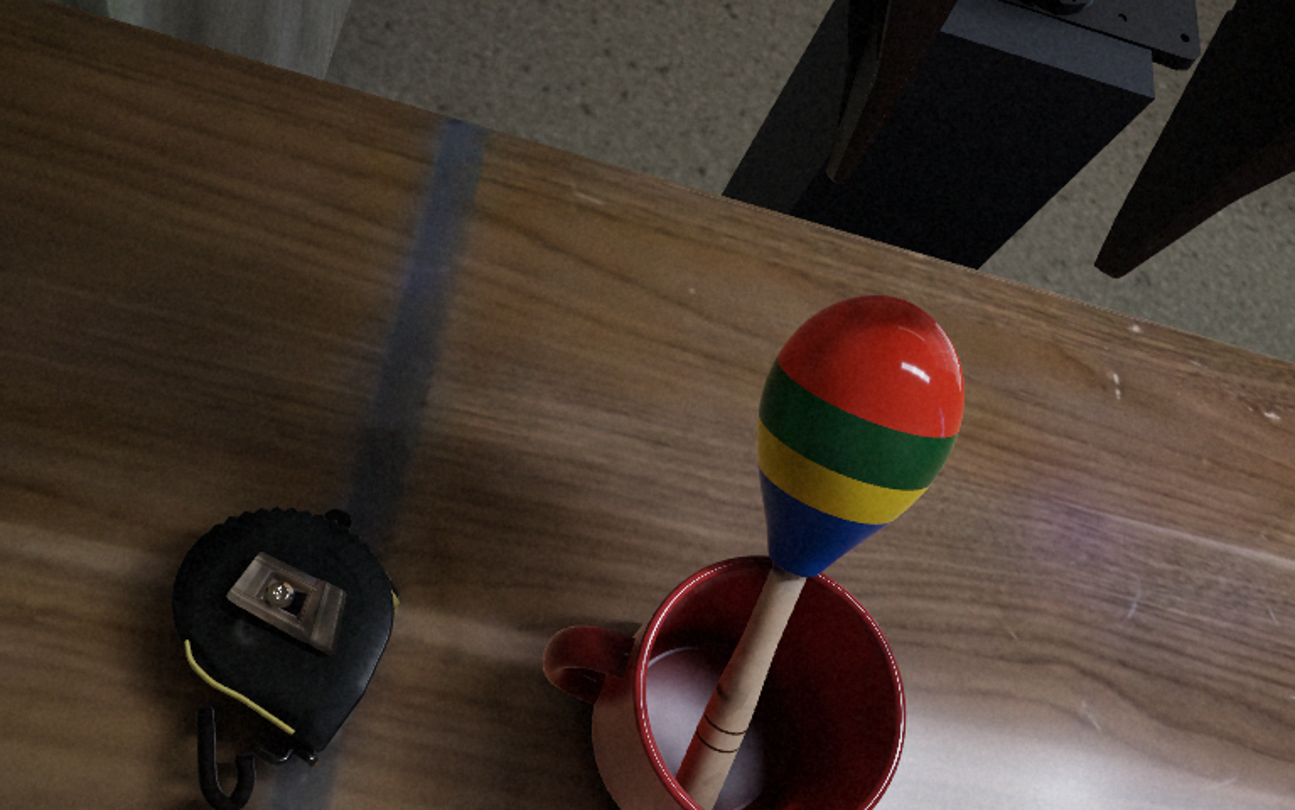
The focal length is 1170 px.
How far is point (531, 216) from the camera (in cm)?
49.7
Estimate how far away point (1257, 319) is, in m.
1.797
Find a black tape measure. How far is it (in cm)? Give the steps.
Pixel: (306, 642)
Edge pixels: (194, 545), (379, 662)
Size in the image = √((379 - 194)² + (662 - 545)²) = 219 px
Real size ≈ 7.1 cm
Depth = focal length × real size / size in the image = 1170 × 7.1 / 219 = 37.9 cm
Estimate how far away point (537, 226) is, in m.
0.495
